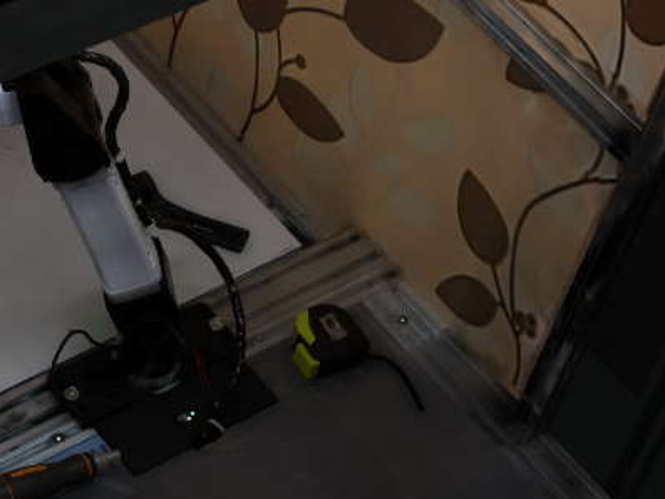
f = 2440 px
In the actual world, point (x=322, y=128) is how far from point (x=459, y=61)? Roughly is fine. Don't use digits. one foot
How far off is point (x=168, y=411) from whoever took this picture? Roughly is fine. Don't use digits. eight feet
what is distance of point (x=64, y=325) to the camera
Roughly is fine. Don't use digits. eight feet
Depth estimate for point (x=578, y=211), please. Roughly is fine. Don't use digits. eight feet
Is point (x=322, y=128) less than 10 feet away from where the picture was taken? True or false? true
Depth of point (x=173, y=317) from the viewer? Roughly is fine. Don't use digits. eight feet
